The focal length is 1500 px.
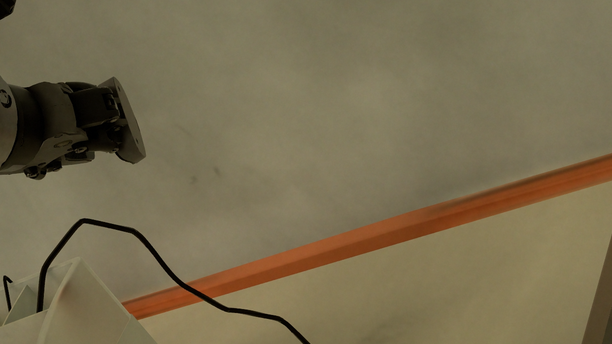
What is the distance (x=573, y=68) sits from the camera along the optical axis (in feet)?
4.506

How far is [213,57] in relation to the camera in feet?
4.955

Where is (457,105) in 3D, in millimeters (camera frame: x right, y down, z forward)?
(146, -64, 1446)

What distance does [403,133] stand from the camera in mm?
1491

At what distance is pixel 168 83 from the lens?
155.3cm

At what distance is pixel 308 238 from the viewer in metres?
1.631

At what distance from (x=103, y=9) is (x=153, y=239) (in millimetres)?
314

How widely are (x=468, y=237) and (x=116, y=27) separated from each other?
416mm

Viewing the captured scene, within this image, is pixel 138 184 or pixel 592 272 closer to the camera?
pixel 592 272

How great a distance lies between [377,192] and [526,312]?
0.296 meters

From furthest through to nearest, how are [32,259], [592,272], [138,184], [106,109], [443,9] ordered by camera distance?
[32,259]
[138,184]
[443,9]
[592,272]
[106,109]

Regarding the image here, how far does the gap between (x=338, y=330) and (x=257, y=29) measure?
0.999 feet

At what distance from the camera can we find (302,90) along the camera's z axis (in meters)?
1.499

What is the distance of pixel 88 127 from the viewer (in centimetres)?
99.7

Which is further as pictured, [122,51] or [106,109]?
[122,51]

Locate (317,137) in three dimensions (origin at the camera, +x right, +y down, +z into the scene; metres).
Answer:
(0.011, -0.035, 1.533)

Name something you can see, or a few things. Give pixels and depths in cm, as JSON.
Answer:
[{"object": "black cable", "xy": [174, 276], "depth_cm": 135.0}]

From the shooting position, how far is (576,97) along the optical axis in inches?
54.86
